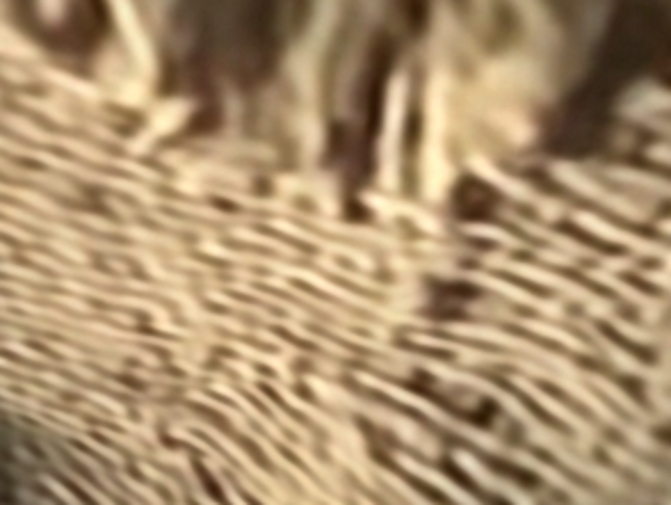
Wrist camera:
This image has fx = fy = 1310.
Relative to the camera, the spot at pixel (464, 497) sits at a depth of 154 mm.
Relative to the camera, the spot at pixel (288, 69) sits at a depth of 107 mm.
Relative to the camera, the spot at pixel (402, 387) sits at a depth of 146 mm.
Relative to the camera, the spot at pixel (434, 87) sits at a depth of 108 mm.
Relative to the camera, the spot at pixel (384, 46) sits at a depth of 105 mm.
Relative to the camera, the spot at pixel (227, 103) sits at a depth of 110 mm.
